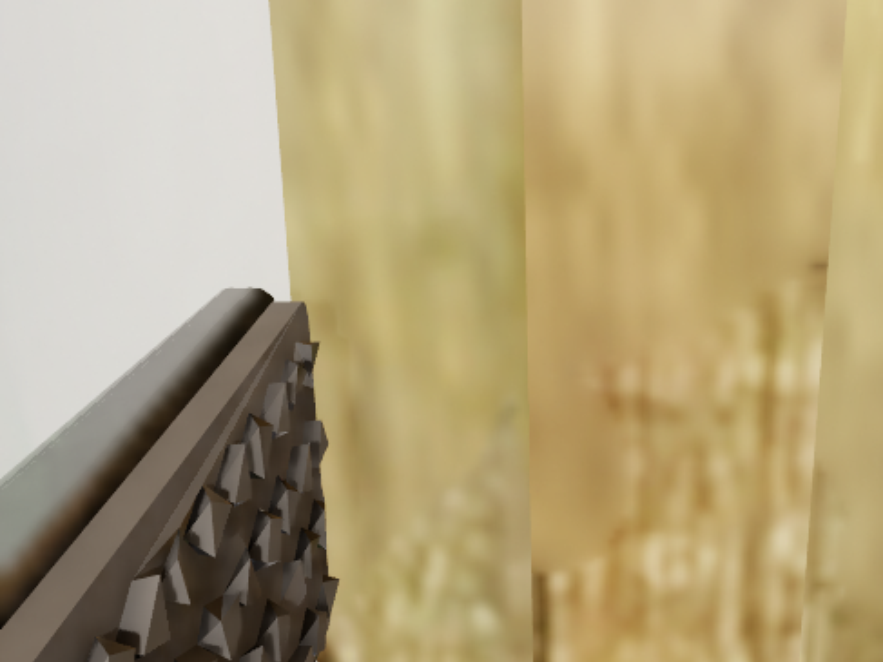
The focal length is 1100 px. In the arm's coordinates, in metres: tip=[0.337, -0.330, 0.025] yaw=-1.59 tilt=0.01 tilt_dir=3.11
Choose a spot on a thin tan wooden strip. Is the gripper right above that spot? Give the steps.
Thin tan wooden strip: pixel (660, 358)
Going straight down, the gripper lands at: (654, 418)
Gap right in the image ≈ 0.000 m
Gap up in the image ≈ 0.005 m
Image right, in the arm's axes = (cos(yaw), sin(yaw)) = (cos(-1.59), sin(-1.59)) = (-0.019, -1.000)
Image up, in the arm's axes = (-sin(yaw), cos(yaw)) = (1.000, -0.019)
Move = gap right × image right + gap up × image up = 0.000 × (-0.019, -1.000) + 0.005 × (1.000, -0.019) = (0.005, 0.000) m
Target = tip + move = (0.337, -0.330) + (0.005, 0.000) = (0.342, -0.330) m
Distance to move = √(0.005² + 0.000²) = 0.005 m
Lined up (within 0.02 m)? 0.005 < 0.02, so yes
